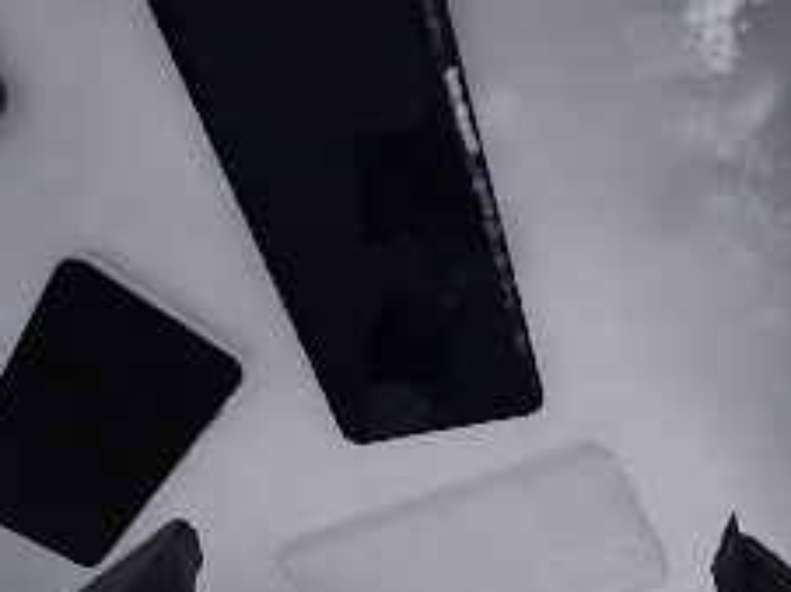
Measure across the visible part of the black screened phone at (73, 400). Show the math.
True size ≈ 7.1 cm
Endpoints: (7, 367), (188, 458)
Size in pixels = √((188 - 7)² + (458 - 367)²) = 203 px
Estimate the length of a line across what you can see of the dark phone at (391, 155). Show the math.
True size ≈ 7.5 cm
Endpoints: (241, 215), (478, 122)
Size in pixels = √((478 - 241)² + (215 - 122)²) = 255 px
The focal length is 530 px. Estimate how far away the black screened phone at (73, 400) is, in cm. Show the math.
Depth = focal length × true size / size in pixels = 530 × 7.1 / 203 = 18.5 cm
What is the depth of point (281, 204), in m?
0.156
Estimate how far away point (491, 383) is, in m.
0.177
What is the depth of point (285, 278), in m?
0.166
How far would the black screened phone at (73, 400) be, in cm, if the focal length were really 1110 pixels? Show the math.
Depth = focal length × true size / size in pixels = 1110 × 7.1 / 203 = 38.8 cm
